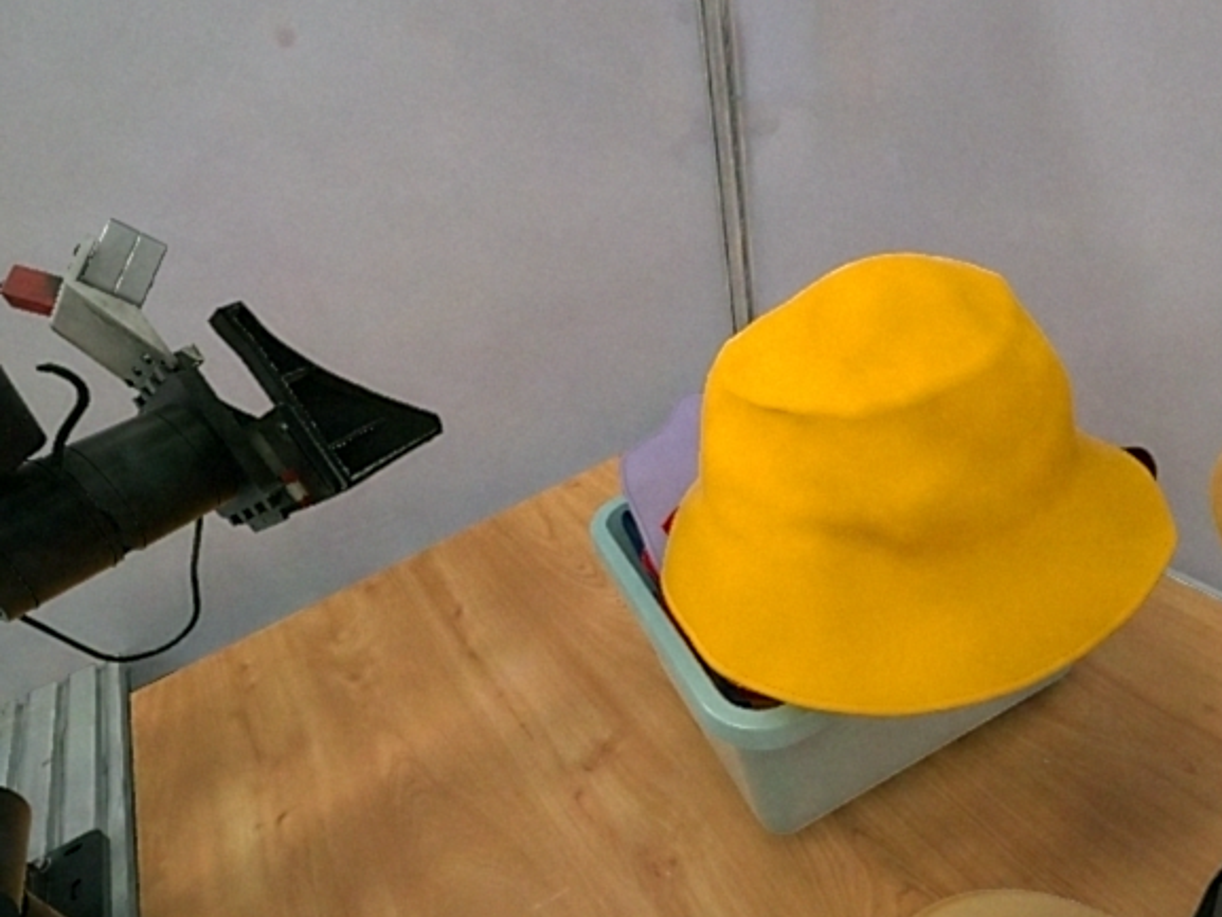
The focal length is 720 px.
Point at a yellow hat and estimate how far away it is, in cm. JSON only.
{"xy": [971, 577], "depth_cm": 30.8}
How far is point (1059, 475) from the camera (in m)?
0.314
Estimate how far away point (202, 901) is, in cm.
45.0
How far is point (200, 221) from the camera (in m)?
0.567
